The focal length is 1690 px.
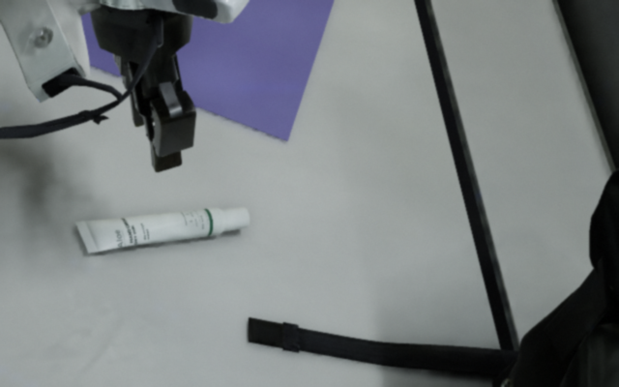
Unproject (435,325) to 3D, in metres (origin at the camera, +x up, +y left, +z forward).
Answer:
(-0.108, -0.104, 1.387)

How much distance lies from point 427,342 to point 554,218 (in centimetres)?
23.6

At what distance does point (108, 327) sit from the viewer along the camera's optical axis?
126.9 centimetres

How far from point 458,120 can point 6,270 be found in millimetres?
514

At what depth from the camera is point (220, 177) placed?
143.3 cm

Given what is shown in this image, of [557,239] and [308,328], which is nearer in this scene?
[308,328]

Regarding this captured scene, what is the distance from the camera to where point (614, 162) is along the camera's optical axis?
1655mm

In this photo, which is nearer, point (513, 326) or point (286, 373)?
point (286, 373)

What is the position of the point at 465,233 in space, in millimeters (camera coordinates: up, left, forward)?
(-35, -137, 1485)

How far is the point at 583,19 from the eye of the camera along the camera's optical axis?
177.6cm

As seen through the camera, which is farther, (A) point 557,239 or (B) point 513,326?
(A) point 557,239

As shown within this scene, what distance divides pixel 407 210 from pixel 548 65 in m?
0.321

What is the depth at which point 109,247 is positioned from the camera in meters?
1.317

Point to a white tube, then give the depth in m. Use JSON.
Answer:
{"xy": [103, 233], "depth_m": 1.322}

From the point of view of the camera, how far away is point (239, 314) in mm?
1323

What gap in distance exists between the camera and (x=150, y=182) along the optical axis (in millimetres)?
1401

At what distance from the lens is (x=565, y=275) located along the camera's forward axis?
148.6cm

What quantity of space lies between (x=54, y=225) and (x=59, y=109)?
14.0cm
